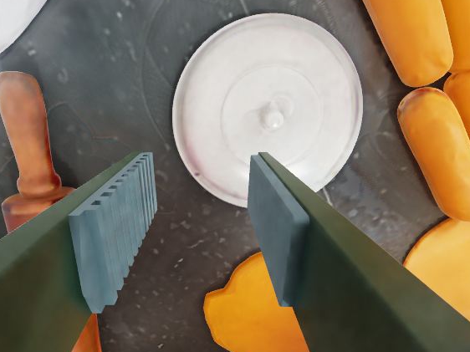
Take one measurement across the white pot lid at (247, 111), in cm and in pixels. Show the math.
True span ≈ 15.8 cm
Edges: (173, 128), (361, 86)
Span in pixels = √((361 − 173)² + (128 − 86)²) = 193 px
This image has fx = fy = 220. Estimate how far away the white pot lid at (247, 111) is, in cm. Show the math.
Depth = focal length × true span ÷ span in pixels = 220 × 15.8 ÷ 193 = 18.0 cm
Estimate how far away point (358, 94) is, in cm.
18.2
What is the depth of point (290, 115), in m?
0.170
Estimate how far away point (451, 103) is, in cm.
16.4
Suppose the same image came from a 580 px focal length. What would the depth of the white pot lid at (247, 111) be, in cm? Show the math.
Depth = focal length × true span ÷ span in pixels = 580 × 15.8 ÷ 193 = 47.5 cm
